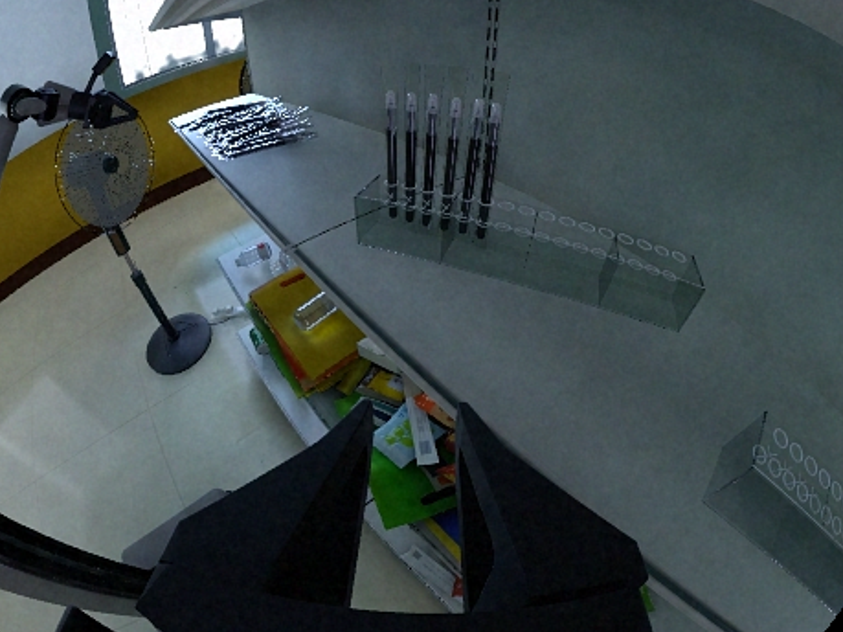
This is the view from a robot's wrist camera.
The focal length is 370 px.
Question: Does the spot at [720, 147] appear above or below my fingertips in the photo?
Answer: above

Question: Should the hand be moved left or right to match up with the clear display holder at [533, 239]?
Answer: right

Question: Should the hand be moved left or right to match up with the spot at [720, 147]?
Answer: right

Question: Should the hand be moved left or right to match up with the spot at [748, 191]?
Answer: right

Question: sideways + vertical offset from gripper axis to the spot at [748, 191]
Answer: right by 28.7 cm, up by 7.9 cm

